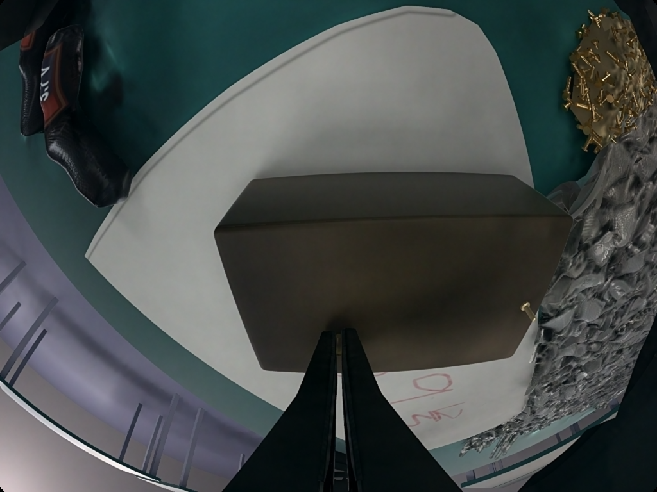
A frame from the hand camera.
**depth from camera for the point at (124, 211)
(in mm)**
123

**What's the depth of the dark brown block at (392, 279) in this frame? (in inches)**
3.4

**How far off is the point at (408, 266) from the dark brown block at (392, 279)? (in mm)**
7

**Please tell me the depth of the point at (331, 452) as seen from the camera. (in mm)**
74

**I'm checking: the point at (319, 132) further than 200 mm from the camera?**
No

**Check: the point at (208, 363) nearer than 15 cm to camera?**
No

